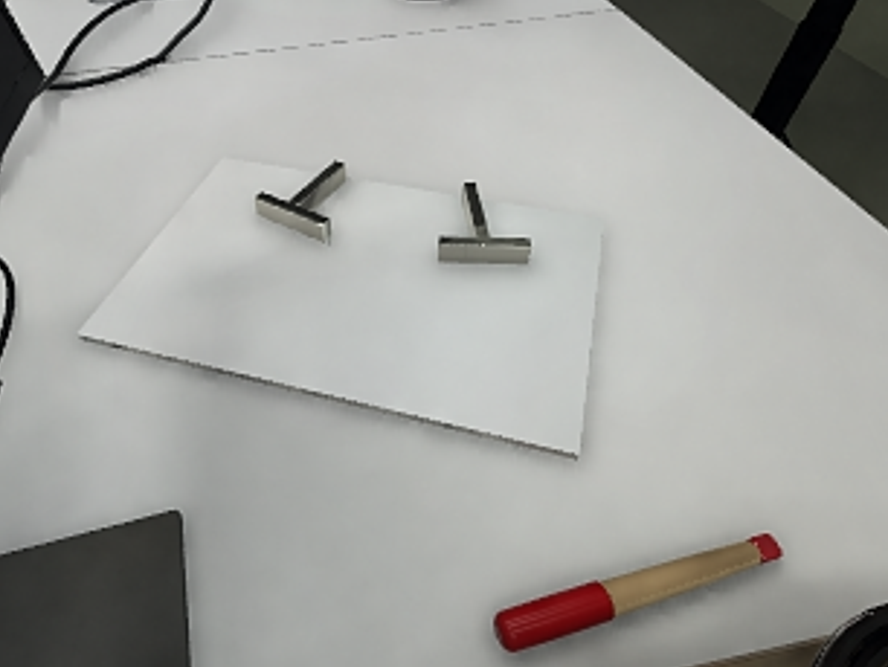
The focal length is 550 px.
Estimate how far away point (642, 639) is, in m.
0.230
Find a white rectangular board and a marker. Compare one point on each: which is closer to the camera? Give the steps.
White rectangular board: pixel (509, 314), depth: about 33.2 cm
Marker: pixel (753, 549), depth: about 23.9 cm
Comparison: 23.9 < 33.2
Closer to the camera: marker
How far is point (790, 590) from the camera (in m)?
0.241
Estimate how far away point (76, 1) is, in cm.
65.0
